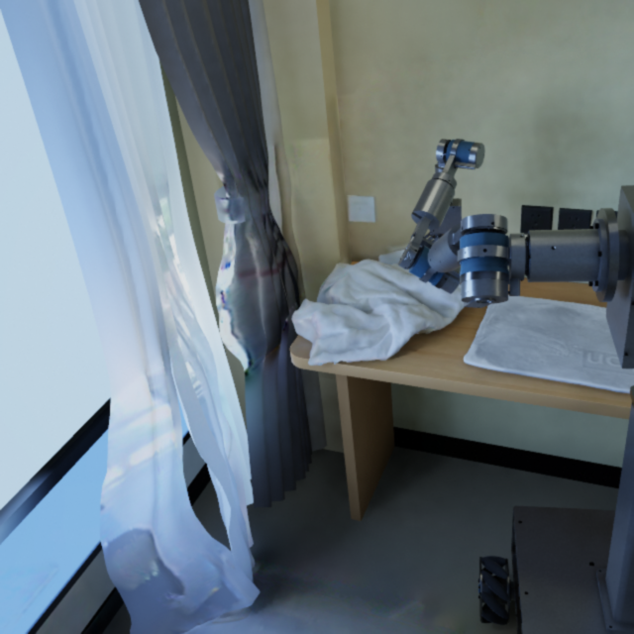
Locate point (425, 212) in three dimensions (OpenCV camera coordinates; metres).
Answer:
(0.247, -0.238, 1.710)

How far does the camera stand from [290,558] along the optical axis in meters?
2.406

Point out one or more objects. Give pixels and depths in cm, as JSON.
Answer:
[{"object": "white square", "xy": [355, 208], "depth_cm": 234.1}]

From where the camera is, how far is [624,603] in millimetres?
1692

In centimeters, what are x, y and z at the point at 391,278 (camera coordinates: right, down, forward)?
(21.5, -10.9, 215.2)

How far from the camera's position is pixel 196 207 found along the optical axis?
2458mm

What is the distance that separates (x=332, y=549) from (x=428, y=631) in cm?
41.8

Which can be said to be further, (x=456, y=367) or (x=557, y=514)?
(x=557, y=514)

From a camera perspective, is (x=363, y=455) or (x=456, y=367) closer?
(x=456, y=367)

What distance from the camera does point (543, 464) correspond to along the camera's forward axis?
2.583m

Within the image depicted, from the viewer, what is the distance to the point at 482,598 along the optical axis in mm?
2037

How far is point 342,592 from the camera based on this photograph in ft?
7.459

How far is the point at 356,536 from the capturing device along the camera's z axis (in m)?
2.456

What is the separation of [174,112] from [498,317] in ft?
3.746

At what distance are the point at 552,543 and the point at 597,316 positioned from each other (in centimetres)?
61.2

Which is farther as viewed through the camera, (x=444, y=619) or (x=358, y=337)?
(x=444, y=619)

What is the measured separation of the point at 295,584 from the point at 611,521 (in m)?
0.951

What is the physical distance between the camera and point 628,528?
158.7 cm
